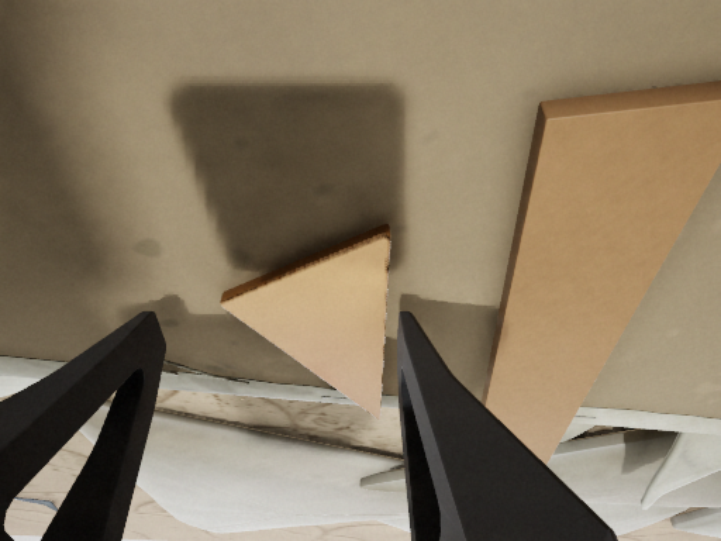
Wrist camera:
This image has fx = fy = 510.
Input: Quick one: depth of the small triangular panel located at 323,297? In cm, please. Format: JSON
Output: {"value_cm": 13.9}
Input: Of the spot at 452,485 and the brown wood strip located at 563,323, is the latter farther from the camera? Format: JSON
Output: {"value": true}
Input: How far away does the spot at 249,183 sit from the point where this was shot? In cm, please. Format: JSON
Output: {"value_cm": 11.2}
